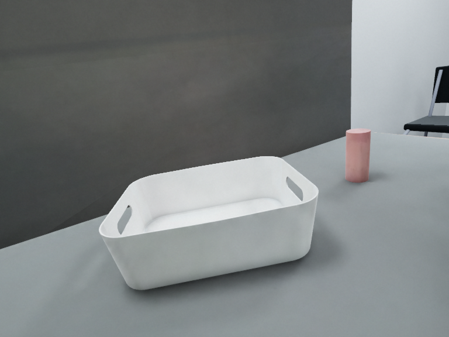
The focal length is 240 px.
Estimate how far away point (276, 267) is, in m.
0.309
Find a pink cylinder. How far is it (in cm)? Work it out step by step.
Position in the image: (353, 168)
Edges: (356, 182), (358, 128)
Apparent size = sqrt((358 - 356)^2 + (182 - 128)^2) = 54 px
Real size: about 11.0 cm
Depth = focal length * real size / apparent size = 240 * 11.0 / 54 = 48.9 cm
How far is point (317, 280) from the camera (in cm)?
28.1
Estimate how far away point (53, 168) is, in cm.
49.8
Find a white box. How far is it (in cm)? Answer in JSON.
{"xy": [181, 210], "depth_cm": 48.2}
